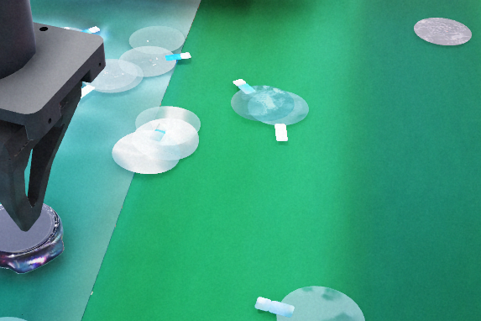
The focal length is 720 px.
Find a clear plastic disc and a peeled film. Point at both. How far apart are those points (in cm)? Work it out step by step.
Clear plastic disc: pixel (160, 112), depth ≈ 49.7 cm
Peeled film: pixel (274, 97), depth ≈ 50.4 cm
Offset across the image ≈ 8.0 cm
Depth offset = 50.4 - 49.7 = 0.7 cm
Total distance = √(offset across the image² + depth offset²) = √(8.0² + 0.7²) = 8.0 cm
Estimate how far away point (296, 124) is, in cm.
48.6
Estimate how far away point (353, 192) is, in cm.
43.4
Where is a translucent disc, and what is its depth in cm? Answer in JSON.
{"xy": [163, 142], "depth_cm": 47.0}
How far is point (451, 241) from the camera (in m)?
0.401
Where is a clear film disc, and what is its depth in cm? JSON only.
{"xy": [305, 318], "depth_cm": 36.1}
